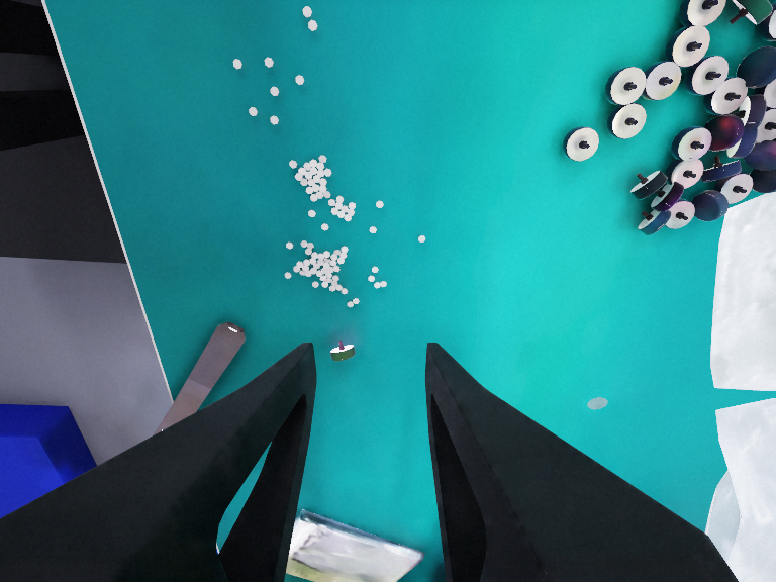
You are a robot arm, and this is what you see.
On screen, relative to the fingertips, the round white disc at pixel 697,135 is higher.
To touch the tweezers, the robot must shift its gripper 6.4 centimetres left, 2.5 centimetres down and 2.0 centimetres forward.
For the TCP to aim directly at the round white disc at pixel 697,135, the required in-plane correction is 8.7 centimetres right and 5.9 centimetres up.
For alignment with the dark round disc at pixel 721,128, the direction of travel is right.
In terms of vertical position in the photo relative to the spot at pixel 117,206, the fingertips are further down.
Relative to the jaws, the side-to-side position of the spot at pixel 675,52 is 7.4 centimetres right.
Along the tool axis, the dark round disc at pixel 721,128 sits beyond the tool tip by 1.9 centimetres.
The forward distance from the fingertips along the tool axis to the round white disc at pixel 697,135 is 2.1 centimetres.
